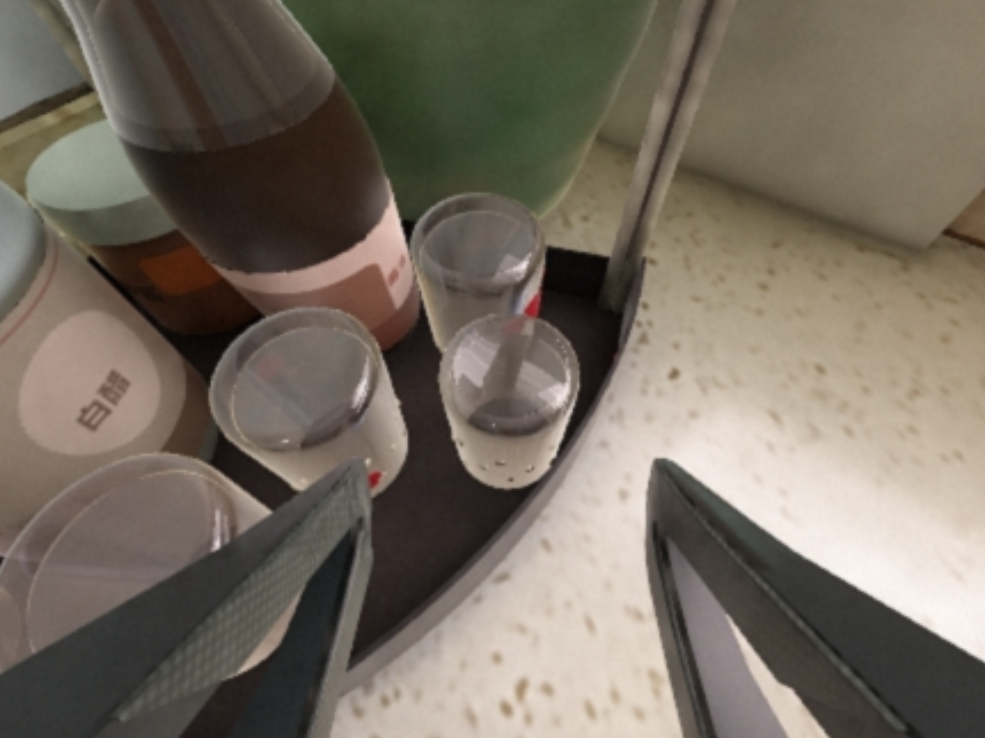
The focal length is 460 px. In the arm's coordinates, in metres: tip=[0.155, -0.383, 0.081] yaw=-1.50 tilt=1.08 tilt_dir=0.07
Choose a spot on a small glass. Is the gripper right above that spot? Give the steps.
Small glass: pixel (502, 358)
Going straight down, the gripper lands at: (503, 564)
Error right in the image ≈ 0.000 m
Error up in the image ≈ 0.050 m
Image right, in the arm's axes = (cos(yaw), sin(yaw)) = (cos(-1.50), sin(-1.50)) = (0.071, -0.997)
Image up, in the arm's axes = (-sin(yaw), cos(yaw)) = (0.997, 0.071)
Move = error right × image right + error up × image up = 0.000 × (0.071, -0.997) + 0.050 × (0.997, 0.071) = (0.050, 0.004) m
New position = tip + move = (0.155, -0.383) + (0.050, 0.004) = (0.205, -0.379) m
Length of the move = √(0.050² + 0.004²) = 0.050 m
Lined up (within 0.02 m)? 0.050 ≥ 0.02, so no
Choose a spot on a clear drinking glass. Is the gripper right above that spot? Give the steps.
Clear drinking glass: pixel (296, 363)
Going straight down, the gripper lands at: (503, 564)
Error right in the image ≈ -0.066 m
Error up in the image ≈ 0.045 m
Image right, in the arm's axes = (cos(yaw), sin(yaw)) = (cos(-1.50), sin(-1.50)) = (0.071, -0.997)
Image up, in the arm's axes = (-sin(yaw), cos(yaw)) = (0.997, 0.071)
Move = error right × image right + error up × image up = -0.066 × (0.071, -0.997) + 0.045 × (0.997, 0.071) = (0.040, 0.069) m
New position = tip + move = (0.155, -0.383) + (0.040, 0.069) = (0.195, -0.314) m
Length of the move = √(0.040² + 0.069²) = 0.080 m
Lined up (within 0.02 m)? 0.080 ≥ 0.02, so no
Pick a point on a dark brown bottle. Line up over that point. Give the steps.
Dark brown bottle: pixel (195, 30)
Going straight down, the gripper lands at: (503, 564)
Error right in the image ≈ -0.059 m
Error up in the image ≈ 0.065 m
Image right, in the arm's axes = (cos(yaw), sin(yaw)) = (cos(-1.50), sin(-1.50)) = (0.071, -0.997)
Image up, in the arm's axes = (-sin(yaw), cos(yaw)) = (0.997, 0.071)
Move = error right × image right + error up × image up = -0.059 × (0.071, -0.997) + 0.065 × (0.997, 0.071) = (0.061, 0.063) m
New position = tip + move = (0.155, -0.383) + (0.061, 0.063) = (0.216, -0.320) m
Length of the move = √(0.061² + 0.063²) = 0.088 m
Lined up already (within 0.02 m)? 0.088 ≥ 0.02, so no
